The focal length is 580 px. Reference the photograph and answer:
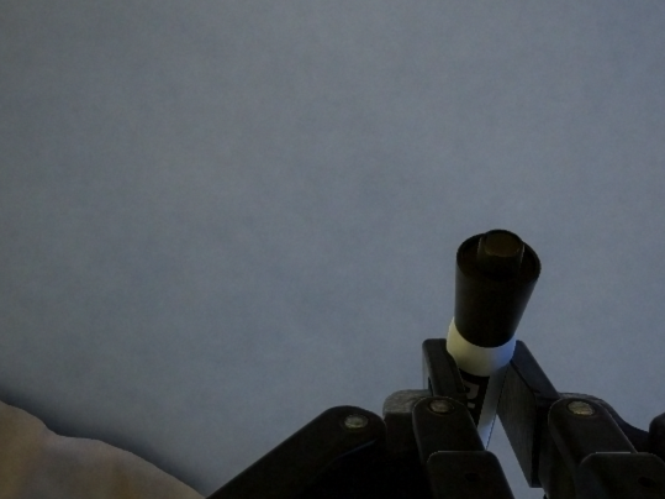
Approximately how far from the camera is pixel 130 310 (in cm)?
23.6

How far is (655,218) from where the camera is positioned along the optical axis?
10.02 inches

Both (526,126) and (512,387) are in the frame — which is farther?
(526,126)

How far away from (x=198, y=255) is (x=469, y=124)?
0.124 meters

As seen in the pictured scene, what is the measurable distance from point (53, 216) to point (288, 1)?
0.122m

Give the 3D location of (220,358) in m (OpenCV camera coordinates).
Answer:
(-0.046, 0.045, 0.244)

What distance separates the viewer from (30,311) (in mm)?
232

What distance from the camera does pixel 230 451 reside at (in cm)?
25.2

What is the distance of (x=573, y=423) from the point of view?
112mm

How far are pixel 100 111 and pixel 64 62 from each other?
0.069 feet

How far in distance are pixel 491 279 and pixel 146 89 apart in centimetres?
15.6

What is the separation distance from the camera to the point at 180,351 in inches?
9.51

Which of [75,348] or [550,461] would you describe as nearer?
[550,461]

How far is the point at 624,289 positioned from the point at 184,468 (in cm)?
21.1

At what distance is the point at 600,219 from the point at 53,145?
0.748ft

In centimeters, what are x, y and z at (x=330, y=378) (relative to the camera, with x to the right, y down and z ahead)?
(-0.1, 5.6, 25.1)

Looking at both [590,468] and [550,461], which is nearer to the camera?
[590,468]

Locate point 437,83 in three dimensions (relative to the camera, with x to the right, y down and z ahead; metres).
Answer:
(0.043, -0.068, 0.232)

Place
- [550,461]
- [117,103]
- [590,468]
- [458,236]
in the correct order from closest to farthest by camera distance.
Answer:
1. [590,468]
2. [550,461]
3. [117,103]
4. [458,236]

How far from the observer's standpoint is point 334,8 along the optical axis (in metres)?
0.222

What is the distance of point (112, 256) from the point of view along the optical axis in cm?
23.1

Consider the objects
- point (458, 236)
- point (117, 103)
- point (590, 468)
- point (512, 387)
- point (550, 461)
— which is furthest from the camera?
point (458, 236)

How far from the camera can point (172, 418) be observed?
247 millimetres
